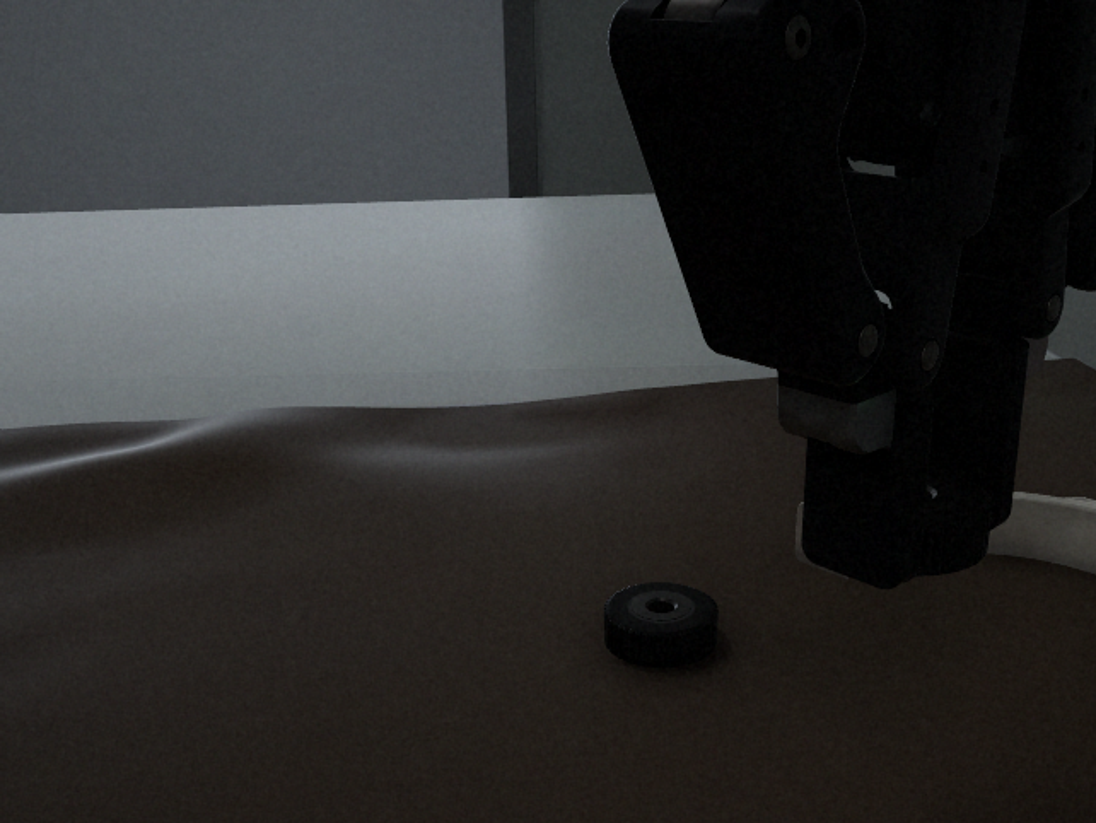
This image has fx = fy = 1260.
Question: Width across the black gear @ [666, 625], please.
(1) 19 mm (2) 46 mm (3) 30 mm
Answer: 3

